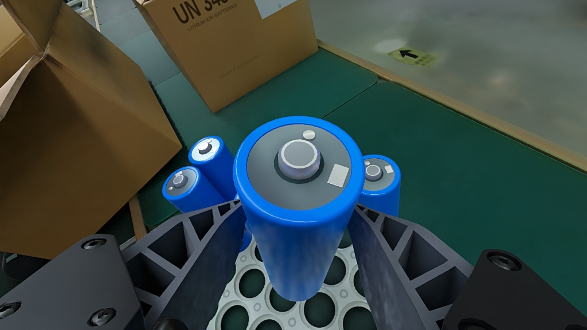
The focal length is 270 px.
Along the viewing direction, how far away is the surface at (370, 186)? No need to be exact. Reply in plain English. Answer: That's 20 cm.
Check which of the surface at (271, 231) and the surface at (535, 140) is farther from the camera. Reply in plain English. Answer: Probably the surface at (535, 140).
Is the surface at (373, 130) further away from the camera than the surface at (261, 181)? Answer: Yes.
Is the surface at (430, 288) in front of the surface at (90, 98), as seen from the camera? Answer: Yes.
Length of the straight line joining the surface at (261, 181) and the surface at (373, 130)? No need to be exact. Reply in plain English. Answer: Straight line: 39 cm.
